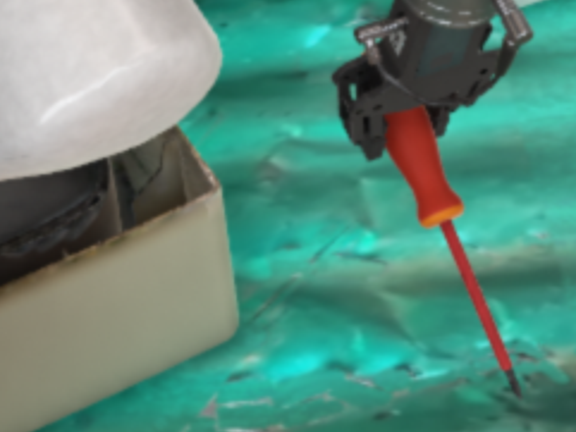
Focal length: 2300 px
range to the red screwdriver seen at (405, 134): 1.2m
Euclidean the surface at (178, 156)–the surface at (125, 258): 0.1m
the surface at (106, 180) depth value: 1.2m
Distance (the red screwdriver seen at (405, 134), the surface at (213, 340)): 0.2m
